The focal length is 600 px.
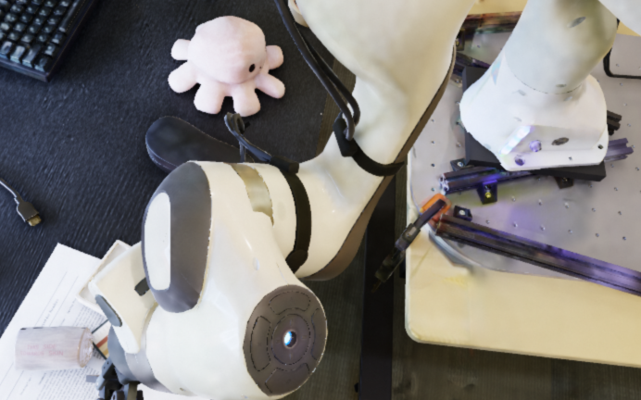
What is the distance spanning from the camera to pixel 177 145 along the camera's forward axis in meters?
0.830

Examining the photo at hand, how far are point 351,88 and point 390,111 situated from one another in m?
1.471

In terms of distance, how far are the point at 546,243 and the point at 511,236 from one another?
0.220 ft

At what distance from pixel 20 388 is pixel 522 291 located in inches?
25.87

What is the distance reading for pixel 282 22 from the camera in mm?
1002

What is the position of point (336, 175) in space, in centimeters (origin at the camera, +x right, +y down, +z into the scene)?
(1.3, -2.0, 47.7)

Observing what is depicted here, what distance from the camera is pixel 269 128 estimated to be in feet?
2.991

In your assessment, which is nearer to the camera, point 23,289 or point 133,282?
point 133,282

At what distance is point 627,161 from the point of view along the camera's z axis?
93.5cm

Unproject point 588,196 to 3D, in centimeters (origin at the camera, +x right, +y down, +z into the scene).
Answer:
(40.2, -0.6, 90.2)

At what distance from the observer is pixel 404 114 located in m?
0.402

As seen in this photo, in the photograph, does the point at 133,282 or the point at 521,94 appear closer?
the point at 133,282

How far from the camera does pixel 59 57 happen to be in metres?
0.900

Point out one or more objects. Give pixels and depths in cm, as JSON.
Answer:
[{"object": "black cable", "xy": [32, 218], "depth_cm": 80.4}]

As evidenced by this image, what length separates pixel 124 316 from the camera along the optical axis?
0.473 meters

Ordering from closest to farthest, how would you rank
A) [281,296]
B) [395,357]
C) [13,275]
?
[281,296] < [13,275] < [395,357]

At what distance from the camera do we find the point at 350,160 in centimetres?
45.9

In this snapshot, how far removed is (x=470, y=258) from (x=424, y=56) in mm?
548
